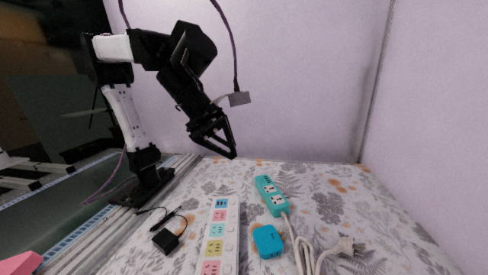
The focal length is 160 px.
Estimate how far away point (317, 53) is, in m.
0.56
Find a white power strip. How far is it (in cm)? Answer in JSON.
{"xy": [226, 233], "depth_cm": 36.5}
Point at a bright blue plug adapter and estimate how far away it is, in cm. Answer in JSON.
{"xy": [270, 237], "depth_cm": 36.2}
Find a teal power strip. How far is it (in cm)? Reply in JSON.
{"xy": [264, 182], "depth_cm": 52.3}
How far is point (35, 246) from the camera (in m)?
0.40
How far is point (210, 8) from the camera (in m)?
0.59
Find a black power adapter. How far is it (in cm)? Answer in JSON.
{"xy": [166, 243], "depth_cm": 35.6}
